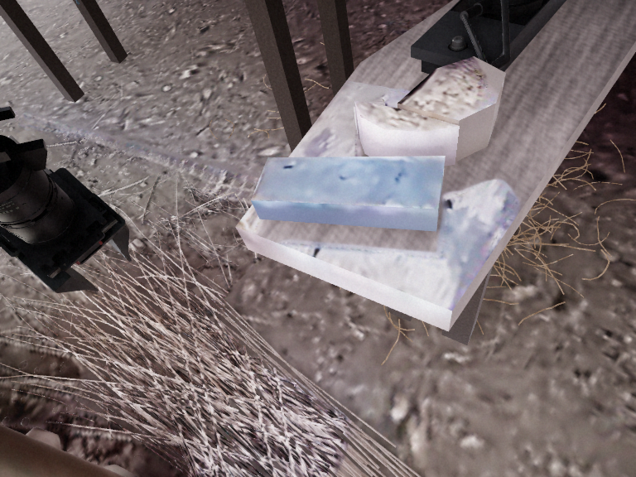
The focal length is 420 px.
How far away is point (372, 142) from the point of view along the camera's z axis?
0.330 metres

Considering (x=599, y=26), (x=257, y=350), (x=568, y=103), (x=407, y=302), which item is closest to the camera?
(x=407, y=302)

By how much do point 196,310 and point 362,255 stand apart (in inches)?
24.46

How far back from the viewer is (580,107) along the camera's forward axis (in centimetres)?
33.8

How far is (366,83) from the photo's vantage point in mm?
406

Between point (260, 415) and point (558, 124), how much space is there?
1.925ft

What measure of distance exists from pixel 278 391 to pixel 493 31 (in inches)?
23.08

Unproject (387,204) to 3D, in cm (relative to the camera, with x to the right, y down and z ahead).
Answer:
(4.7, -2.3, 28.4)

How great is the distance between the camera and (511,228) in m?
0.296

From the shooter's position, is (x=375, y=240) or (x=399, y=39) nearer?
(x=375, y=240)

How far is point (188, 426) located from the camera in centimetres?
71.1

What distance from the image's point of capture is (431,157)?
295mm

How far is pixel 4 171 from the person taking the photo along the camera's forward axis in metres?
0.313

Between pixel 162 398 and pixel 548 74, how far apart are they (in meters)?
0.730

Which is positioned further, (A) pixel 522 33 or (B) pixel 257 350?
(B) pixel 257 350

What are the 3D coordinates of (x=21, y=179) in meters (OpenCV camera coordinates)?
(-0.224, -0.045, 0.321)

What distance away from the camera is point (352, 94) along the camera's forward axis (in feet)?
1.310

